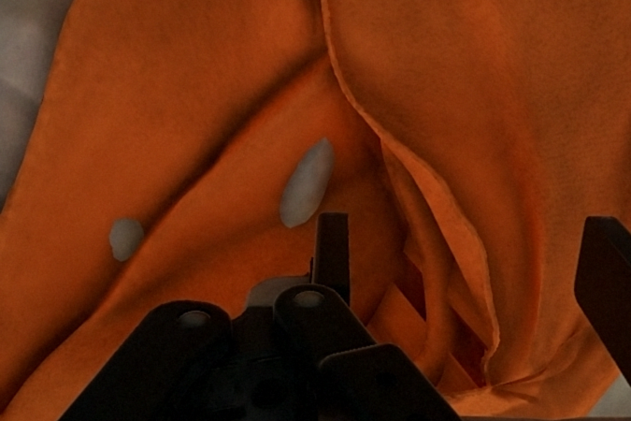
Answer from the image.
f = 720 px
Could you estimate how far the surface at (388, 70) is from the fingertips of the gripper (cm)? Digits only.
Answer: 8.8
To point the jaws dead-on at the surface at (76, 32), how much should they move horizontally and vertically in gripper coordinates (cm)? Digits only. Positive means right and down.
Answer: (-11.0, -3.8)
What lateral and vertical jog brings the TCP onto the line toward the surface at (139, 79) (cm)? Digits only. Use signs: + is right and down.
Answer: (-9.5, -2.1)
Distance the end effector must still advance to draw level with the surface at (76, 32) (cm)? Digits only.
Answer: 7.2
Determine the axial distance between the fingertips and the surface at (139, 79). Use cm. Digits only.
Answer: 8.3
